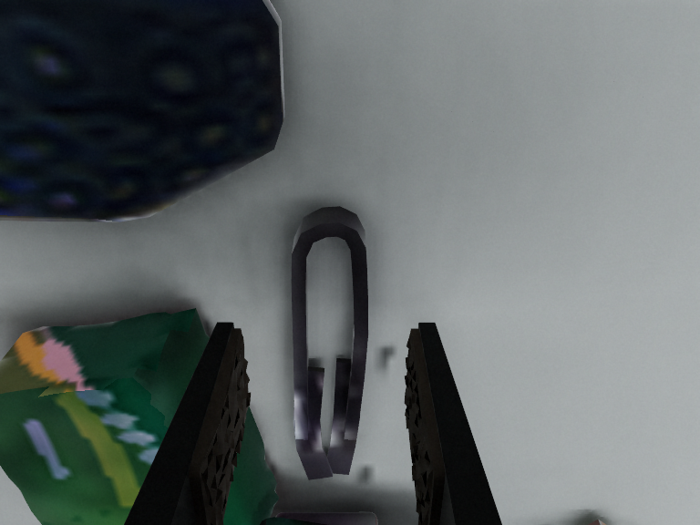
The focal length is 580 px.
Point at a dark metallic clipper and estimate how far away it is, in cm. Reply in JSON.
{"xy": [313, 445], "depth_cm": 20.0}
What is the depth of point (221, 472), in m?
0.121
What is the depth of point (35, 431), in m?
0.158
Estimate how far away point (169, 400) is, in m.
0.156
